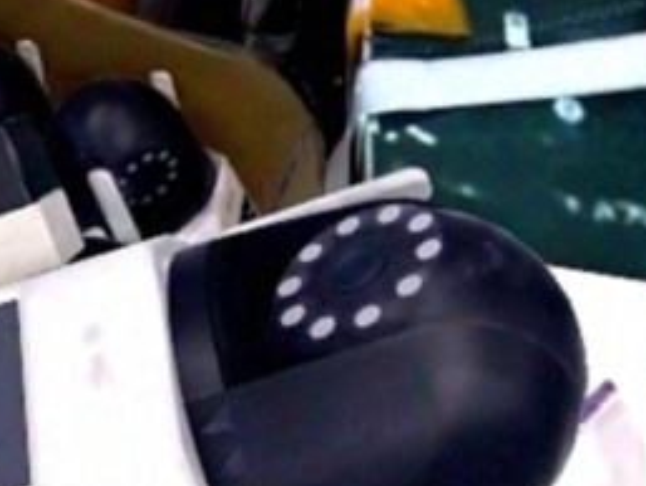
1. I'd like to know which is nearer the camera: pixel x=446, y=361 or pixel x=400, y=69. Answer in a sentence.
Looking at pixel x=446, y=361 and pixel x=400, y=69, the camera sits closer to pixel x=446, y=361.
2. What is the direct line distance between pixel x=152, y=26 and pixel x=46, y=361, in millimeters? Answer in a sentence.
Going straight from pixel x=152, y=26 to pixel x=46, y=361 covers 602mm.
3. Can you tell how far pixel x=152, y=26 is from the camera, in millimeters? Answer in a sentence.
From where the picture was taken, pixel x=152, y=26 is about 882mm away.
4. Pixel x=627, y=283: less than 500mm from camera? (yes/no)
no
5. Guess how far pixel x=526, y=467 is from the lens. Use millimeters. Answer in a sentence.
The z-distance from the camera to pixel x=526, y=467 is 317mm.
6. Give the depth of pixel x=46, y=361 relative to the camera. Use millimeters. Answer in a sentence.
Relative to the camera, pixel x=46, y=361 sits at a depth of 316mm.
